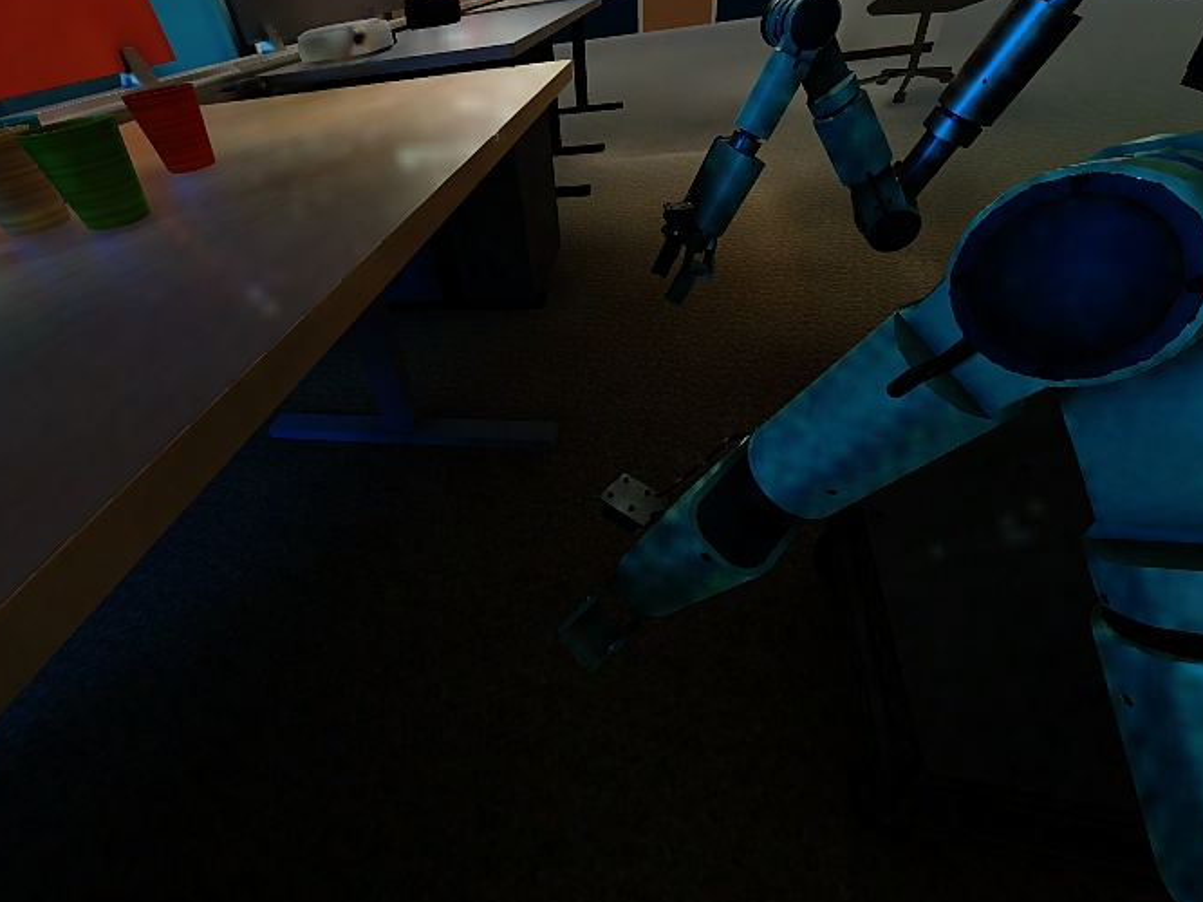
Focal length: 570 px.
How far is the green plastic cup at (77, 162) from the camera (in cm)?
51.2
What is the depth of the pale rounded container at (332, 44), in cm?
157.1
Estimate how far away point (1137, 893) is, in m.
0.631
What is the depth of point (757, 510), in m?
0.251
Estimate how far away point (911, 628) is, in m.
0.514
